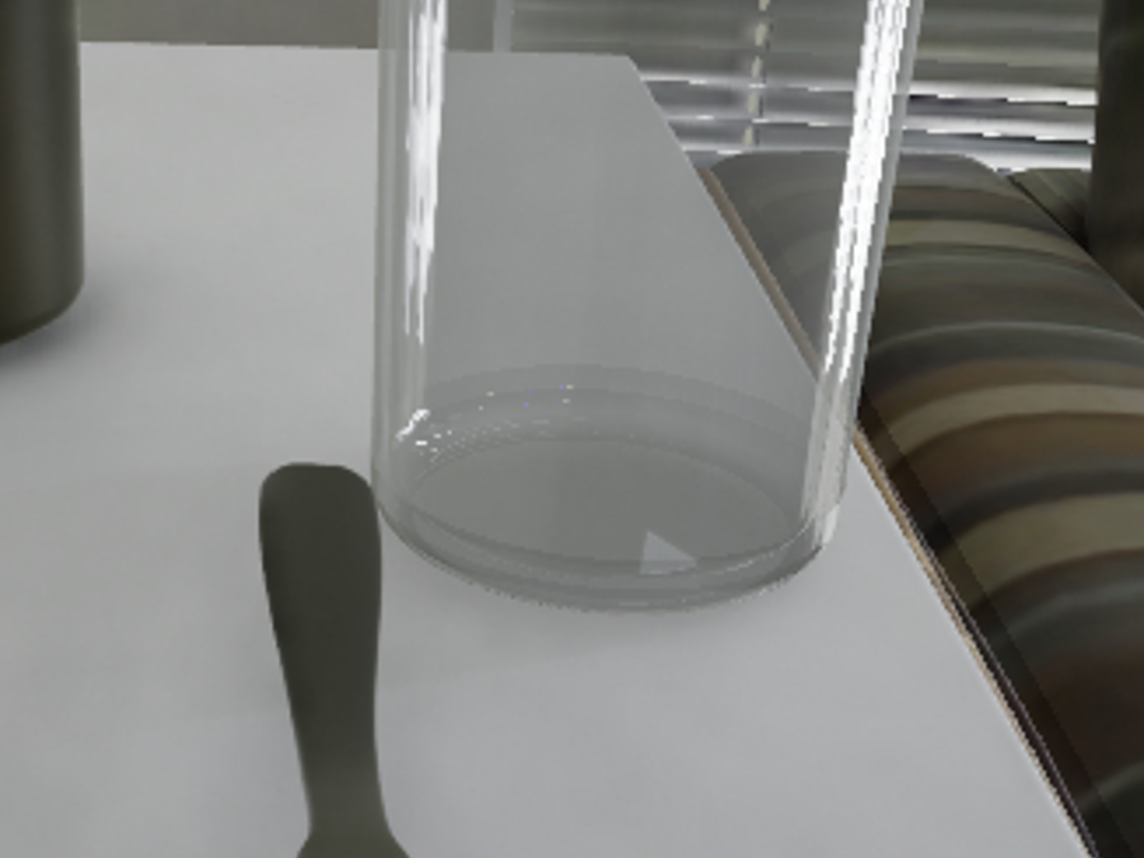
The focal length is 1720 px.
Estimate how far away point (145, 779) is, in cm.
21.2
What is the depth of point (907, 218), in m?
0.577
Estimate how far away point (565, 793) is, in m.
0.211
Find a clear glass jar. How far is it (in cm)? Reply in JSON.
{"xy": [547, 414], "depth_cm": 23.3}
